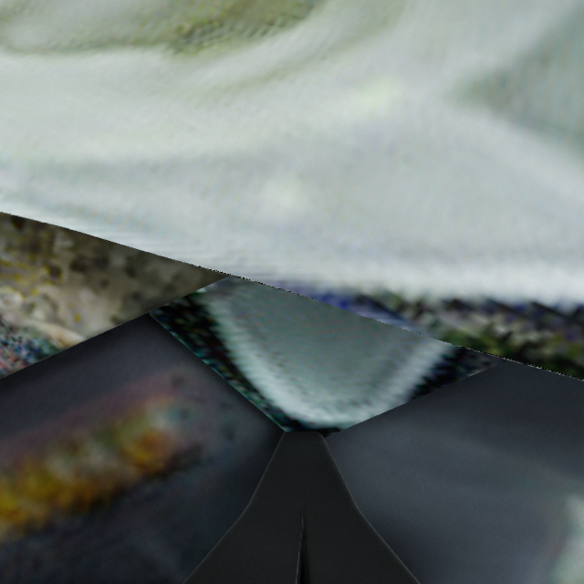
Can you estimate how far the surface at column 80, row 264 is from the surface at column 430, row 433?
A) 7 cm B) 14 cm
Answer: A
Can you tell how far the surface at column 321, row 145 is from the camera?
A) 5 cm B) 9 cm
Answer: A
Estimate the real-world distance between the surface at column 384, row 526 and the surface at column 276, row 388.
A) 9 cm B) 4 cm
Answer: B
